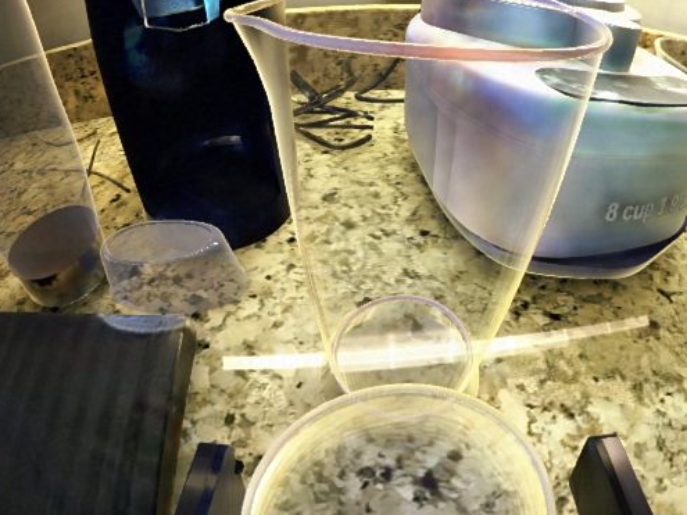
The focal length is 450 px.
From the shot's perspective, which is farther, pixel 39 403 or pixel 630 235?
pixel 630 235

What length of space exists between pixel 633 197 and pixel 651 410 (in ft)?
0.392

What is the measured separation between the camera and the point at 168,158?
0.330m

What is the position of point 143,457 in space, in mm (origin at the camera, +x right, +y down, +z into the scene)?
(-92, 91, 175)

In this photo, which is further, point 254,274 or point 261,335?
point 254,274

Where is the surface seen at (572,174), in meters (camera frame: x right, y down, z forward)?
(0.116, -0.042, 0.202)

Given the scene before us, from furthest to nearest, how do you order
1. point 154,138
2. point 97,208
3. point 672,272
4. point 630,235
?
point 97,208, point 154,138, point 672,272, point 630,235

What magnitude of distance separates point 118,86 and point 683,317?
41.0 cm

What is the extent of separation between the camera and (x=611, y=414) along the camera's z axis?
0.193 meters

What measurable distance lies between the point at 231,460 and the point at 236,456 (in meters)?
0.112

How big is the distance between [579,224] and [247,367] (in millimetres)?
199

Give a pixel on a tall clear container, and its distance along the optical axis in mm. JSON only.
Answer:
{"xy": [415, 210], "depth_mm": 95}

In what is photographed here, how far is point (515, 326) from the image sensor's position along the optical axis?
0.793ft

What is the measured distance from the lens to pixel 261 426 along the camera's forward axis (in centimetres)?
20.7

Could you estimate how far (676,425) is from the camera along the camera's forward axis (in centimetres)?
18.0

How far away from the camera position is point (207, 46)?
0.290 metres

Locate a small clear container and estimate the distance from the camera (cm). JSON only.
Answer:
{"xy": [146, 269], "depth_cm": 24.1}

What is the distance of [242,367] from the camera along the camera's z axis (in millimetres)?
233

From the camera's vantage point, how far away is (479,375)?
221 mm
